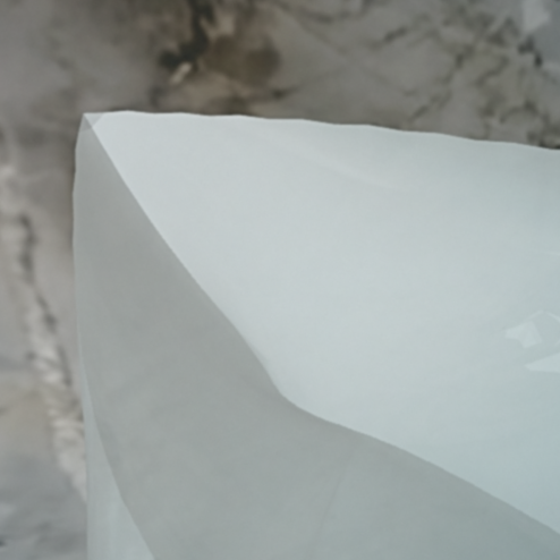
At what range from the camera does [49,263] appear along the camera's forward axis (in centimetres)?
12.5

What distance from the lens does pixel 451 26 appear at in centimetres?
13.6

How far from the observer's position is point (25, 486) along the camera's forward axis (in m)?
0.144

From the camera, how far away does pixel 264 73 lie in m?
0.125

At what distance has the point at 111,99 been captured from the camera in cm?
11.6

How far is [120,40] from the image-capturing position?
0.113 meters

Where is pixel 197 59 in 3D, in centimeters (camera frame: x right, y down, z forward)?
(-1.2, -3.2, 11.9)

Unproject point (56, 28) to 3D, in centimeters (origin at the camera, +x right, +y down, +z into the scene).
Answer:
(-3.0, -3.4, 10.8)

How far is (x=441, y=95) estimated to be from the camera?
0.467 feet

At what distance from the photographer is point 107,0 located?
0.109 m

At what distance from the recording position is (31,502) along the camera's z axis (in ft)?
0.481
